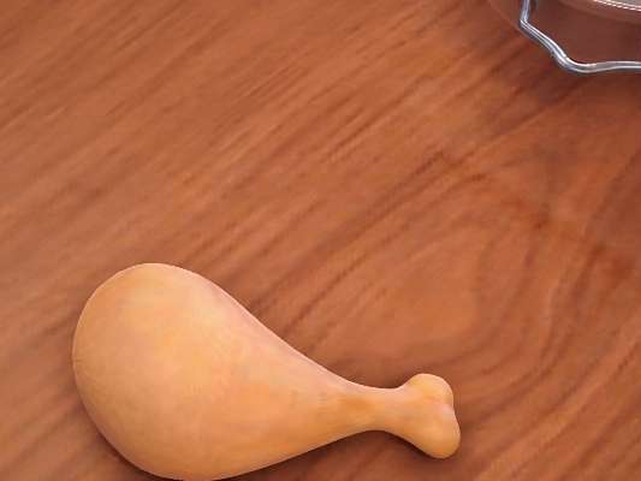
the chicken leg at 155,346 further from lens than the spot at pixel 313,290 -> No
How far away from the viewer does the spot at pixel 587,469 sit? -> 376 mm
Give me the depth of the spot at pixel 499,84. -> 452 mm
What distance is the spot at pixel 592,355 from the camera at? -> 396 mm
Quick one: the spot at pixel 611,206 nearer the lens than the spot at pixel 0,452? -> No
How much distance lies between the chicken leg at 155,346 and the spot at pixel 342,386, point to point? -> 46 mm
Kindly provide the distance between the spot at pixel 611,206 and the spot at pixel 313,290. -> 85 mm
